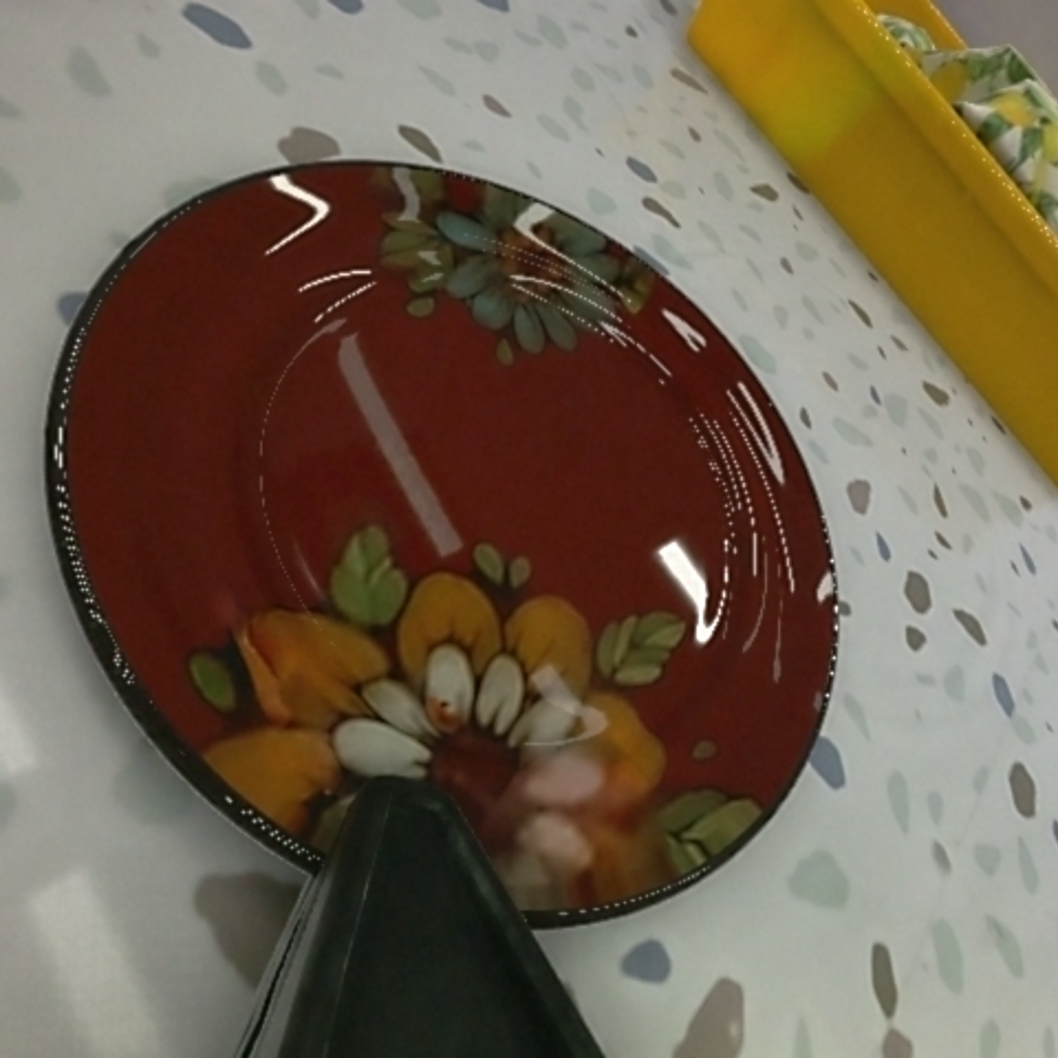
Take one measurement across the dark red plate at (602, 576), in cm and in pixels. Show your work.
True size: about 15.1 cm
Edges: (42, 440), (839, 636)
Apparent size = sqrt((839 - 42)^2 + (636 - 440)^2) = 821 px
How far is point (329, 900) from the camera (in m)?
0.054
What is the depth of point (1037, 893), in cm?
16.2
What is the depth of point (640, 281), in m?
0.155
